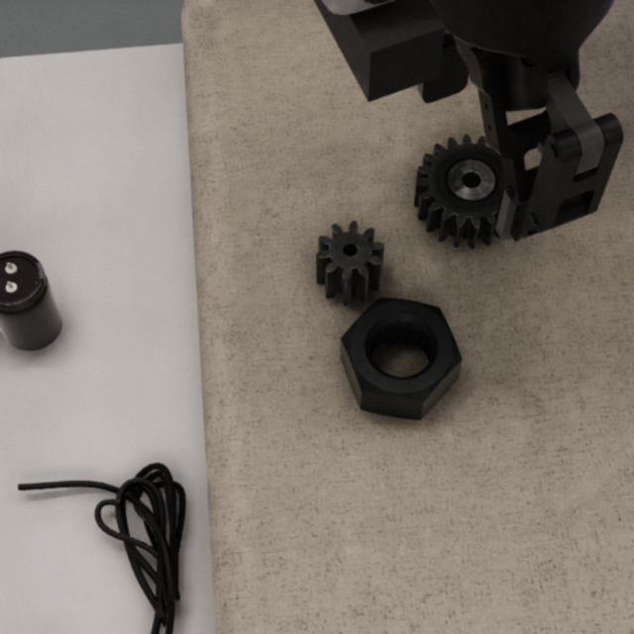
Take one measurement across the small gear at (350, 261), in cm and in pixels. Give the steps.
Physical size ≈ 3.5 cm
Endpoints: (350, 223), (350, 300)
Apparent size = 300 - 223 = 77 px
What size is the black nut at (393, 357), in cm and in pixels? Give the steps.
Physical size ≈ 5.1 cm
Endpoints: (340, 350), (460, 367)
Apparent size = sqrt((460 - 340)^2 + (367 - 350)^2) = 121 px
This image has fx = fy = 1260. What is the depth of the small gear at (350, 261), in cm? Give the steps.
Distance from the camera = focal length * physical size / apparent size = 1260 * 3.5 / 77 = 57.3 cm
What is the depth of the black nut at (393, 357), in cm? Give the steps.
Distance from the camera = focal length * physical size / apparent size = 1260 * 5.1 / 121 = 53.1 cm
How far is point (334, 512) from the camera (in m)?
0.527
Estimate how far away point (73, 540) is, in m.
0.571
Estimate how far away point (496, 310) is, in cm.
56.9
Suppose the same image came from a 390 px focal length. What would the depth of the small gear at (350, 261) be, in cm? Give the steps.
Distance from the camera = focal length * physical size / apparent size = 390 * 3.5 / 77 = 17.7 cm
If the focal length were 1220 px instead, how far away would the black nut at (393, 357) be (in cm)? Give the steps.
Distance from the camera = focal length * physical size / apparent size = 1220 * 5.1 / 121 = 51.4 cm
